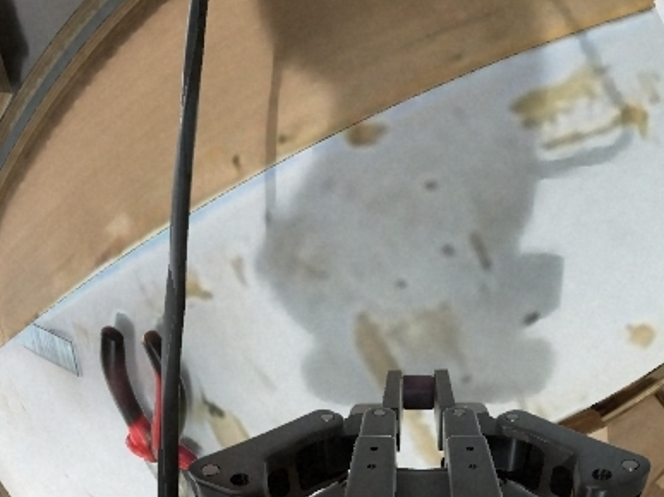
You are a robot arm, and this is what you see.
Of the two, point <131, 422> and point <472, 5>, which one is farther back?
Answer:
Point <131, 422>.
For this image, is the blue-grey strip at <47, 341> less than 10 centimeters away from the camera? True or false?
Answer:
False.
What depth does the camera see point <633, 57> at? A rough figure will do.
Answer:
13 centimeters.
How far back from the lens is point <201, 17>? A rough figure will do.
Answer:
10 centimeters.
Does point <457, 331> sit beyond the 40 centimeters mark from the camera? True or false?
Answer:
False.
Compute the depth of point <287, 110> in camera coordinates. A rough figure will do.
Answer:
18 centimeters.
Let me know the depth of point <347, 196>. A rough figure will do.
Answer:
18 centimeters.
